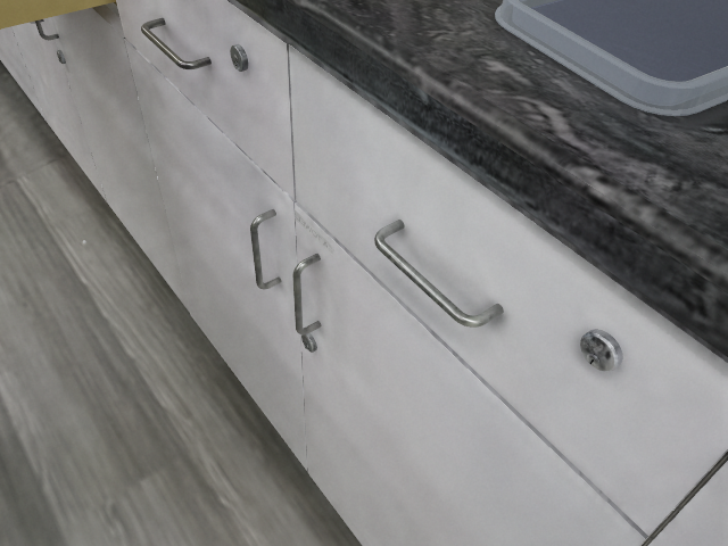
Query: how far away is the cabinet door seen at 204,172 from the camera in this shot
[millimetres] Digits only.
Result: 795
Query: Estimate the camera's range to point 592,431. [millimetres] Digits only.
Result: 401
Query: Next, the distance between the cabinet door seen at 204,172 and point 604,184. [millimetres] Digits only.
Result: 586
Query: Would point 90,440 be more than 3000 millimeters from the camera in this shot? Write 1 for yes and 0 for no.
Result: 0
